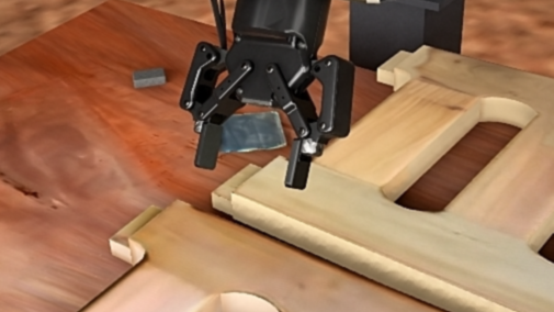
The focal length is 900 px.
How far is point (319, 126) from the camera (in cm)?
67.4
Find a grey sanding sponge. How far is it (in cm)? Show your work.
Location: (159, 74)
Edge pixels: (133, 80), (165, 75)
Size in the image = √((165 - 133)² + (80 - 75)²) = 32 px
Real size ≈ 4.2 cm
Depth = focal length · real size / size in the image = 900 · 4.2 / 32 = 118.1 cm
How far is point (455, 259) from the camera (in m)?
0.786
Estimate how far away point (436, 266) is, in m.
0.781
